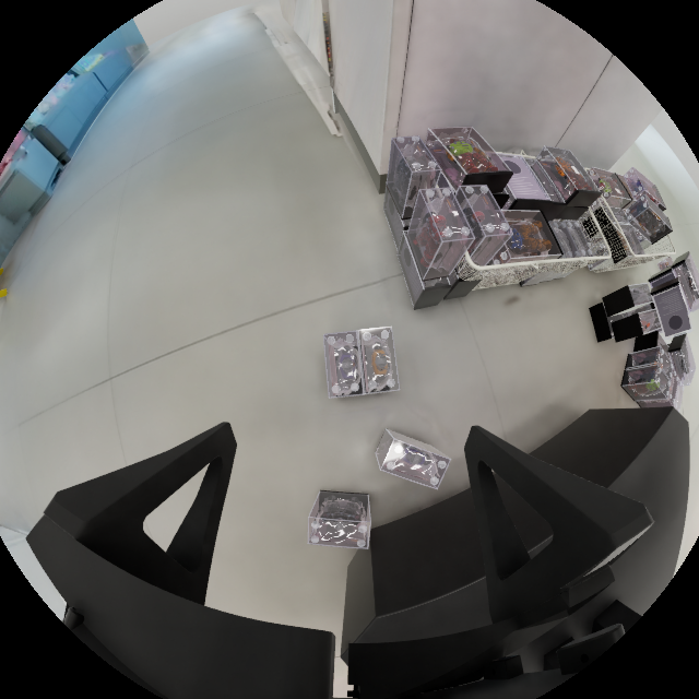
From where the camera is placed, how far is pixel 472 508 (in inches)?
12.35

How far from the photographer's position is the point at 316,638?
0.022 m

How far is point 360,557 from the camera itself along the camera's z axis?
1.077 ft

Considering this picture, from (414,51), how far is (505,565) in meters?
0.456

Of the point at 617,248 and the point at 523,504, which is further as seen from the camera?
the point at 617,248

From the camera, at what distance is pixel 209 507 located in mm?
80

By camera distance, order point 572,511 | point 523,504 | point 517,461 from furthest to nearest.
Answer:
point 523,504 → point 517,461 → point 572,511

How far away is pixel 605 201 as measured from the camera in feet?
1.138

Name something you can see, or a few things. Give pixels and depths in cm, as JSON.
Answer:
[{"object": "case", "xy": [412, 454], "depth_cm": 32.7}, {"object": "white wire basket", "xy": [486, 275], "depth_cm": 37.4}]

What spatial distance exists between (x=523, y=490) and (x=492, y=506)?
2.6 centimetres

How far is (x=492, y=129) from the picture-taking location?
0.320 metres

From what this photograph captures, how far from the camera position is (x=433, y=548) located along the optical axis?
0.259 meters

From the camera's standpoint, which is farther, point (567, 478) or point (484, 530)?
point (484, 530)

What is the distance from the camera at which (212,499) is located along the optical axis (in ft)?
0.270

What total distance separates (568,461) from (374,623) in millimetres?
332

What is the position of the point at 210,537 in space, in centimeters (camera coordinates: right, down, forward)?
(-5.2, 7.0, 7.5)

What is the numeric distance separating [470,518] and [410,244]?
415 millimetres

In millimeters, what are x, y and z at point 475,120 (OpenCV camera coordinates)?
(207, -376, 303)
